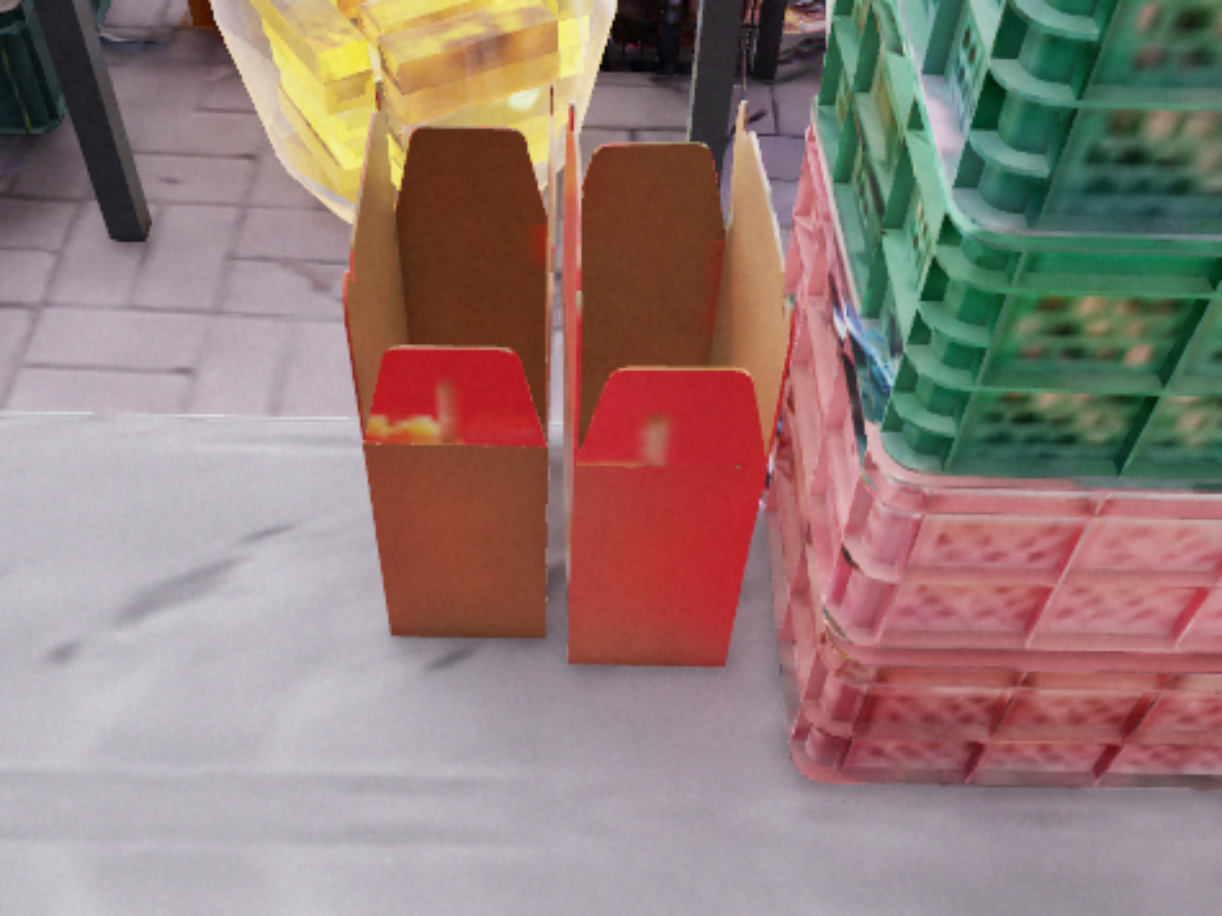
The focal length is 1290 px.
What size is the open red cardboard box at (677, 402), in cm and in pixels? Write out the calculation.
Real size ≈ 43.6 cm
Edges: (677, 142), (677, 666)
Apparent size = 666 − 142 = 524 px
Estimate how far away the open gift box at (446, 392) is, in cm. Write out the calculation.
Real size ≈ 42.9 cm
Edges: (443, 638), (451, 126)
Apparent size = √((451 − 443)² + (638 − 126)²) = 512 px
Depth = focal length × real size / apparent size = 1290 × 42.9 / 512 = 108.1 cm
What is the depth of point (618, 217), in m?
1.092
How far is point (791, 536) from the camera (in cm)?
111.4
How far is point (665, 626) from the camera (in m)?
1.096
